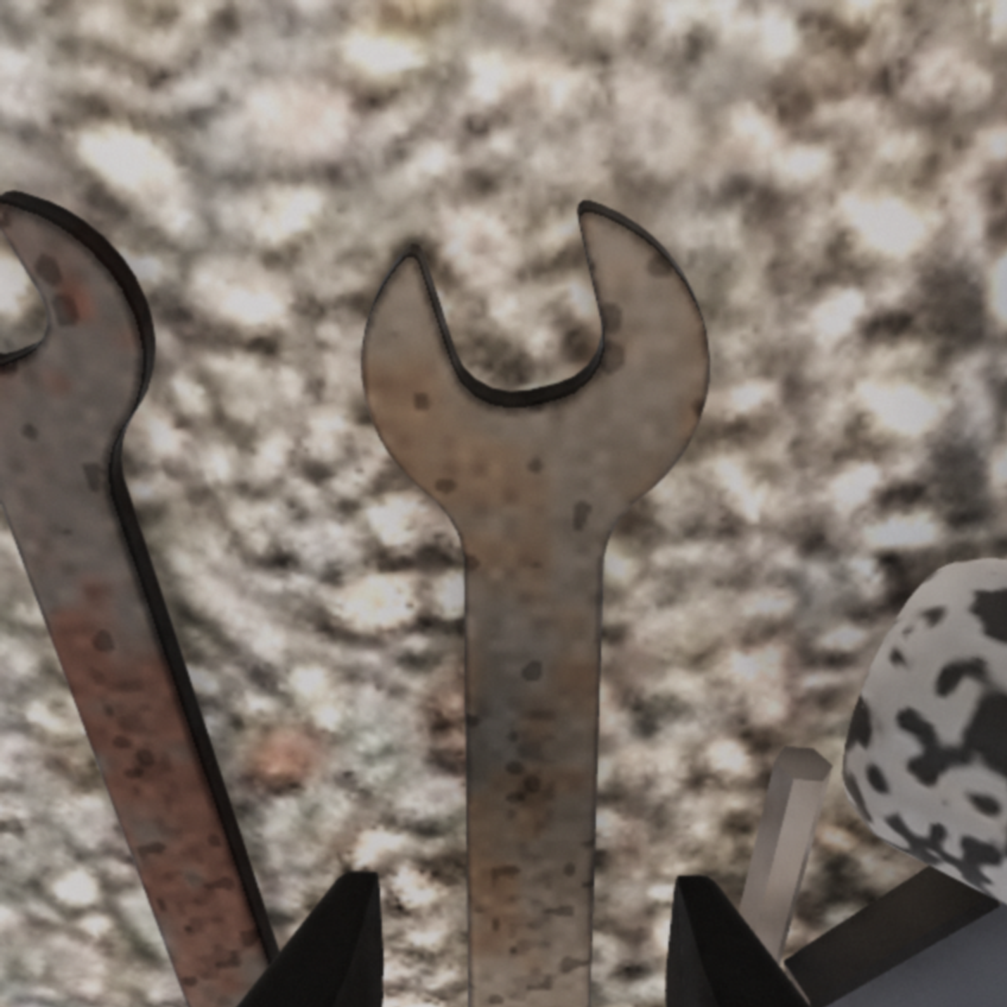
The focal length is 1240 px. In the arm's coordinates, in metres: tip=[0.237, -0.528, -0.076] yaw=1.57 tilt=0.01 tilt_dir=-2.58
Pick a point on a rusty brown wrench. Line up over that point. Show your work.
Rusty brown wrench: pixel (178, 824)
Going straight down, the gripper lands at: (527, 853)
Error right in the image ≈ -0.033 m
Error up in the image ≈ 0.003 m
Image right, in the arm's axes = (cos(yaw), sin(yaw)) = (cos(1.57), sin(1.57)) = (0.001, 1.000)
Image up, in the arm's axes = (-sin(yaw), cos(yaw)) = (-1.000, 0.001)
Move = error right × image right + error up × image up = -0.033 × (0.001, 1.000) + 0.003 × (-1.000, 0.001) = (-0.003, -0.033) m
Target = tip + move = (0.237, -0.528) + (-0.003, -0.033) = (0.234, -0.561) m
Length of the move = √((-0.003)² + (-0.033)²) = 0.033 m
Lined up before the move (within 0.02 m)? 0.033 ≥ 0.02, so no
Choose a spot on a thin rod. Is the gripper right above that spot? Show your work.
Thin rod: pixel (788, 854)
Going straight down, the gripper lands at: (527, 853)
Error right in the image ≈ 0.025 m
Error up in the image ≈ 0.001 m
Image right, in the arm's axes = (cos(yaw), sin(yaw)) = (cos(1.57), sin(1.57)) = (0.001, 1.000)
Image up, in the arm's axes = (-sin(yaw), cos(yaw)) = (-1.000, 0.001)
Move = error right × image right + error up × image up = 0.025 × (0.001, 1.000) + 0.001 × (-1.000, 0.001) = (-0.001, 0.025) m
Target = tip + move = (0.237, -0.528) + (-0.001, 0.025) = (0.236, -0.503) m
Length of the move = √((-0.001)² + 0.025²) = 0.025 m
Lined up (within 0.02 m)? 0.025 ≥ 0.02, so no
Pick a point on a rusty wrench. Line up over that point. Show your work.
Rusty wrench: pixel (601, 453)
Going straight down, the gripper lands at: (527, 853)
Error right in the image ≈ 0.005 m
Error up in the image ≈ 0.042 m
Image right, in the arm's axes = (cos(yaw), sin(yaw)) = (cos(1.57), sin(1.57)) = (0.001, 1.000)
Image up, in the arm's axes = (-sin(yaw), cos(yaw)) = (-1.000, 0.001)
Move = error right × image right + error up × image up = 0.005 × (0.001, 1.000) + 0.042 × (-1.000, 0.001) = (-0.042, 0.005) m
Target = tip + move = (0.237, -0.528) + (-0.042, 0.005) = (0.195, -0.523) m
Length of the move = √((-0.042)² + 0.005²) = 0.042 m
Lined up before the move (within 0.02 m)? 0.042 ≥ 0.02, so no
